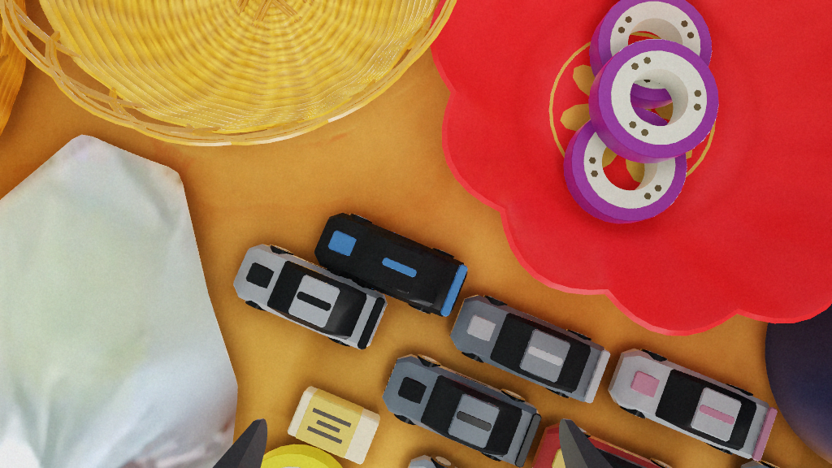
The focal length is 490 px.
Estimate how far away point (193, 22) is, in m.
0.239
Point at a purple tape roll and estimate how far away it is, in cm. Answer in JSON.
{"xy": [669, 172], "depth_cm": 21.9}
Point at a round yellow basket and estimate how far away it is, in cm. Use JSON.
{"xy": [198, 80], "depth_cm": 23.2}
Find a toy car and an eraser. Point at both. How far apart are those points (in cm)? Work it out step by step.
Toy car: at (716, 417), depth ≈ 20.6 cm
Eraser: at (328, 430), depth ≈ 21.5 cm
Gap across the image ≈ 16.5 cm
Depth gap = 21.5 - 20.6 = 0.9 cm
Straight-line distance = √(gap across the image² + depth gap²) = √(16.5² + 0.9²) = 16.5 cm
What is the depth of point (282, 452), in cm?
21.6
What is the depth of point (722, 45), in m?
0.235
